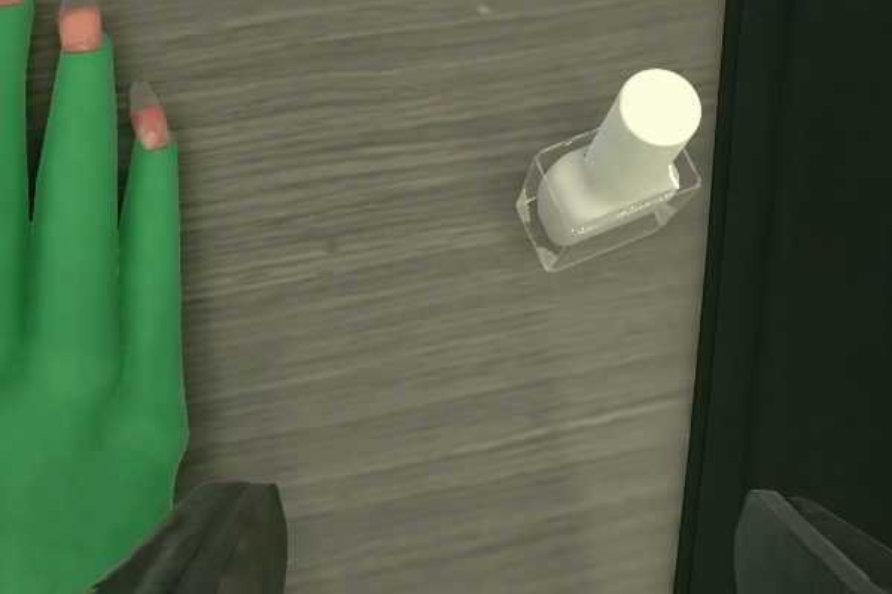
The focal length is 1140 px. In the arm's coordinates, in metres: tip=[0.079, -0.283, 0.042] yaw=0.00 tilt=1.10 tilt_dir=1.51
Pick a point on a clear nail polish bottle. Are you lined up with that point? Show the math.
Clear nail polish bottle: pixel (560, 191)
Where the gripper would land if it went straight down: (416, 545)
Error right in the picture ~ 0.027 m
Error up in the picture ~ 0.070 m
Picture right, in the arm's axes = (cos(yaw), sin(yaw)) = (cos(0.00), sin(0.00)) = (1.000, 0.000)
Picture up, in the arm's axes = (-sin(yaw), cos(yaw)) = (0.000, 1.000)
Move = error right * picture right + error up * picture up = 0.027 * (1.000, 0.000) + 0.070 * (0.000, 1.000) = (0.027, 0.070) m
Goal = tip + move = (0.079, -0.283) + (0.027, 0.070) = (0.106, -0.213) m
Distance to move = sqrt(0.027**2 + 0.070**2) = 0.075 m
Lined up (within 0.02 m)? 0.075 >= 0.02, so no
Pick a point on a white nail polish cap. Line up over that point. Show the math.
White nail polish cap: pixel (669, 103)
Where the gripper would land if it went straight down: (416, 545)
Error right in the picture ~ 0.041 m
Error up in the picture ~ 0.076 m
Picture right, in the arm's axes = (cos(yaw), sin(yaw)) = (cos(0.00), sin(0.00)) = (1.000, 0.000)
Picture up, in the arm's axes = (-sin(yaw), cos(yaw)) = (0.000, 1.000)
Move = error right * picture right + error up * picture up = 0.041 * (1.000, 0.000) + 0.076 * (0.000, 1.000) = (0.041, 0.076) m
Goal = tip + move = (0.079, -0.283) + (0.041, 0.076) = (0.120, -0.207) m
Distance to move = sqrt(0.041**2 + 0.076**2) = 0.086 m
Lined up to begin with (within 0.02 m)? 0.086 >= 0.02, so no
